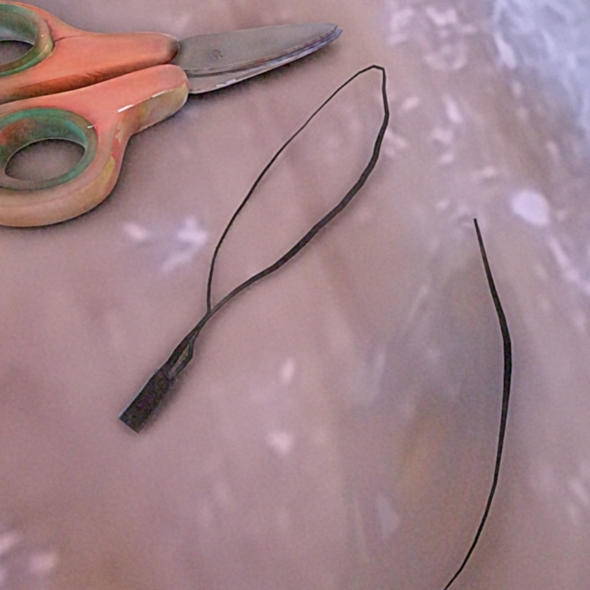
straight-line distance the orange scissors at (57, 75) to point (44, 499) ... 4.0 inches
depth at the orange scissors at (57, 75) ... 4.4 inches
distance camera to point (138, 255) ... 4.2 inches
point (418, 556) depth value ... 3.7 inches
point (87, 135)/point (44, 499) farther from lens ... Point (87, 135)
